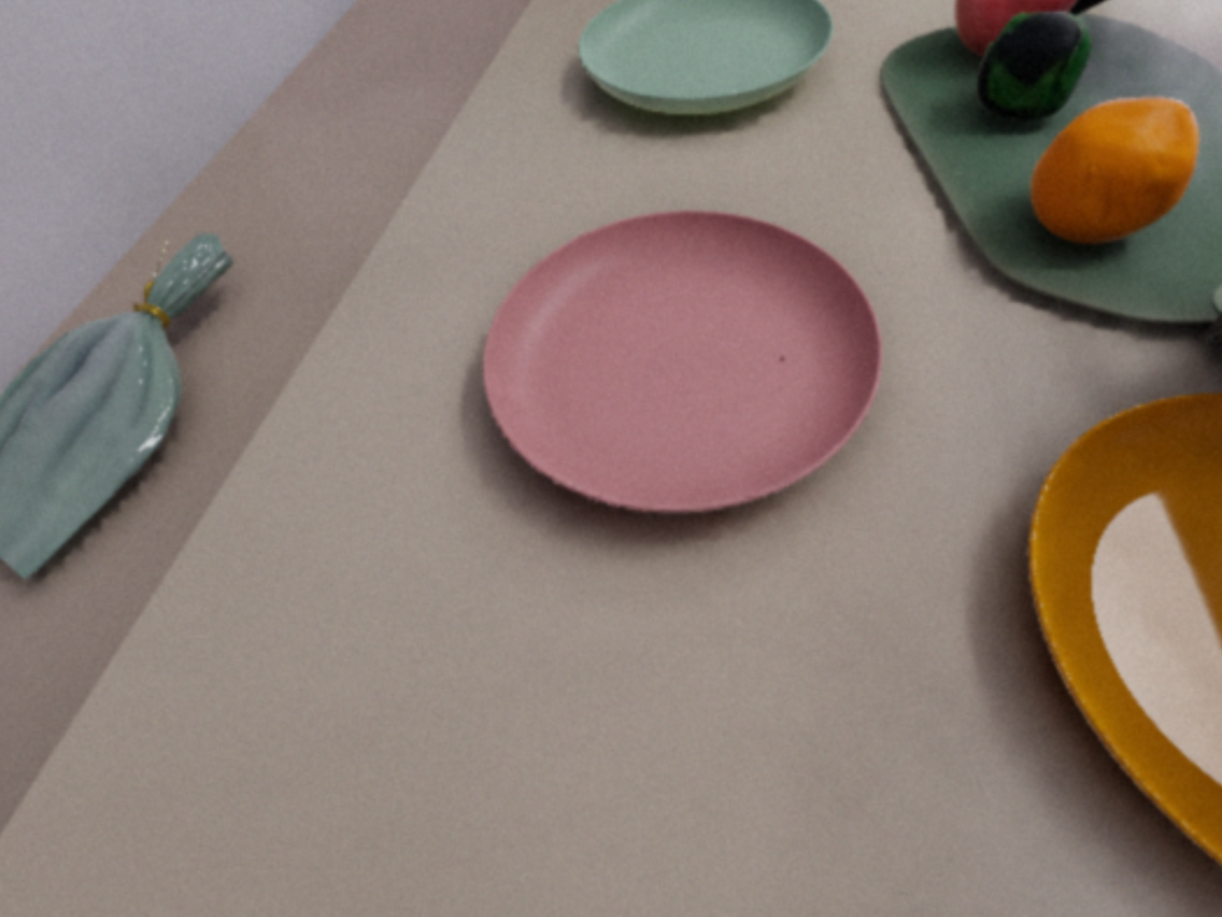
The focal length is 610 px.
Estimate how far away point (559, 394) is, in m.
0.308
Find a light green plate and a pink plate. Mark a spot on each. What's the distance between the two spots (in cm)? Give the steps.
Light green plate: at (683, 31), depth ≈ 50.2 cm
Pink plate: at (708, 417), depth ≈ 29.1 cm
Gap across the image ≈ 33.0 cm
Depth gap = 50.2 - 29.1 = 21.1 cm
Straight-line distance = √(gap across the image² + depth gap²) = √(33.0² + 21.1²) = 39.2 cm
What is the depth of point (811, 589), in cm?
24.7
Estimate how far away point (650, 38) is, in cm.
50.2
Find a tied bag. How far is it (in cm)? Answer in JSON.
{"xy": [61, 457], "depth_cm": 29.8}
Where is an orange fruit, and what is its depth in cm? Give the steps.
Position in the image: (1148, 157)
Edges: (1114, 100), (1114, 239)
Span in pixels = 239 - 100 = 139 px
Actual span ≈ 6.5 cm
Depth = focal length × actual span / span in pixels = 610 × 6.5 / 139 = 28.5 cm
